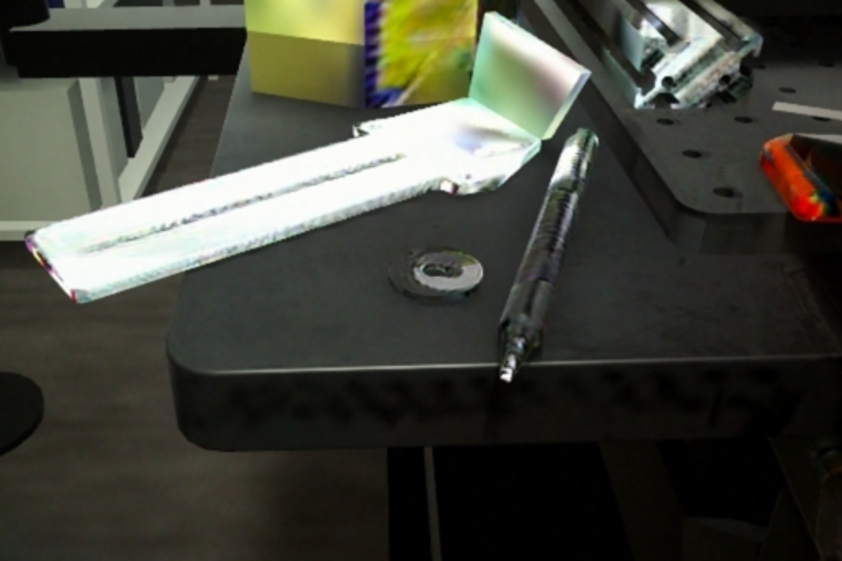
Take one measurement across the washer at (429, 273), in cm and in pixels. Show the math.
Actual span ≈ 2.5 cm
Edges: (388, 273), (482, 273)
Apparent span = 482 - 388 = 94 px
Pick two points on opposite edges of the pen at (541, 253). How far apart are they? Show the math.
Actual span ≈ 1.0 cm
Edges: (526, 248), (565, 262)
Apparent span = sqrt((565 - 526)^2 + (262 - 248)^2) = 41 px
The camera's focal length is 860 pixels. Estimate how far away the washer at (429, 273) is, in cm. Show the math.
Distance = focal length * actual span / apparent span = 860 * 2.5 / 94 = 22.9 cm
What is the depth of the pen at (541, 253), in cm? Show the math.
Distance = focal length * actual span / apparent span = 860 * 1.0 / 41 = 21.0 cm
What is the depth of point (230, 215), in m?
0.253
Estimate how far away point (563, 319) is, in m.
0.212
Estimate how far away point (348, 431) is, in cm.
20.8
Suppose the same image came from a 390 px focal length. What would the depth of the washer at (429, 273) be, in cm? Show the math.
Distance = focal length * actual span / apparent span = 390 * 2.5 / 94 = 10.4 cm
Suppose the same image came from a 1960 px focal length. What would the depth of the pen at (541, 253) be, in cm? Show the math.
Distance = focal length * actual span / apparent span = 1960 * 1.0 / 41 = 47.8 cm
